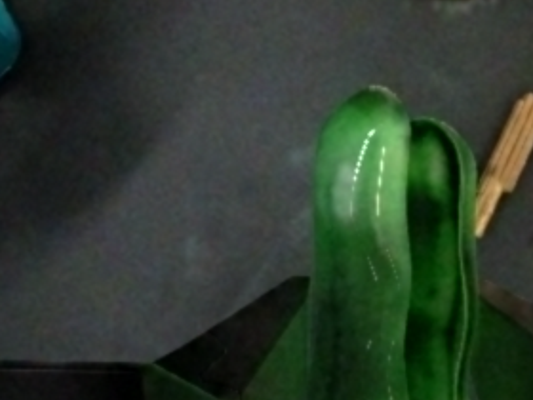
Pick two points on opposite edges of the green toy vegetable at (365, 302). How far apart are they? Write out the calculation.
Actual size ≈ 1.8 cm
Edges: (316, 302), (409, 303)
Apparent size = sqrt((409 - 316)^2 + (303 - 302)^2) = 93 px
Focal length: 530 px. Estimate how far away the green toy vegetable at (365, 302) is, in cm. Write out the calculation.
Distance from the camera = focal length * actual size / apparent size = 530 * 1.8 / 93 = 10.3 cm
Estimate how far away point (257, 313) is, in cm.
8.3
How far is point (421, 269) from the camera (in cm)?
11.0
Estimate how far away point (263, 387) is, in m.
0.067
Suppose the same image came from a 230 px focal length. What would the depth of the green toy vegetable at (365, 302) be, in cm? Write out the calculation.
Distance from the camera = focal length * actual size / apparent size = 230 * 1.8 / 93 = 4.5 cm
